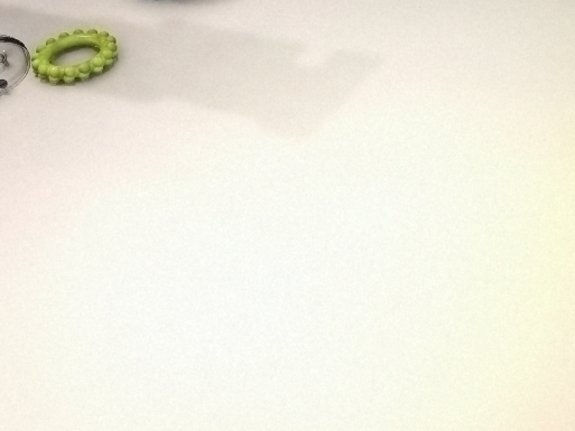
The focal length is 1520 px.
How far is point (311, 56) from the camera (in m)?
1.13
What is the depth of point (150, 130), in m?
1.08
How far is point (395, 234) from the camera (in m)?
0.92
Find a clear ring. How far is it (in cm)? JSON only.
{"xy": [0, 83], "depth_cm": 115.2}
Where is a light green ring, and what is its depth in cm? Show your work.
Location: (64, 40)
Edges: (31, 65), (117, 45)
Span in the image = √((117 - 31)² + (65 - 45)²) = 88 px
Actual span ≈ 6.8 cm
Depth = focal length · actual span / span in the image = 1520 · 6.8 / 88 = 117.5 cm
